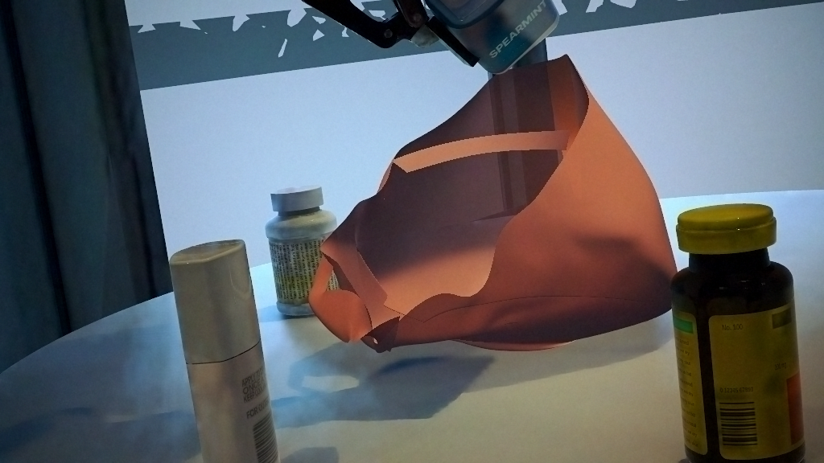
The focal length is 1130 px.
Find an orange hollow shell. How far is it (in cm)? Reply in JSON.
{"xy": [537, 269], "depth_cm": 62.5}
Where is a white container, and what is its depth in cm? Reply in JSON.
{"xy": [223, 424], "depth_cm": 46.5}
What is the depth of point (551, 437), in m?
0.535
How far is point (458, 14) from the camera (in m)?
0.599
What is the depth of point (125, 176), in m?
1.420
